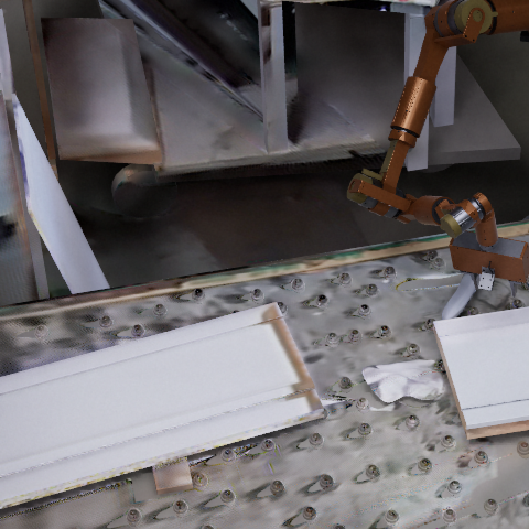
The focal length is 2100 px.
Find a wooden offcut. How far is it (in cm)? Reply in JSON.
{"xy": [179, 477], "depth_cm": 411.2}
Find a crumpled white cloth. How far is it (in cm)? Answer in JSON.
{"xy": [386, 382], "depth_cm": 426.6}
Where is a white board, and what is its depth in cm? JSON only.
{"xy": [66, 412], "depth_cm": 417.7}
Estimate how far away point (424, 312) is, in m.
4.425
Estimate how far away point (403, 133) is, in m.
4.403
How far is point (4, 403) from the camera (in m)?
4.193
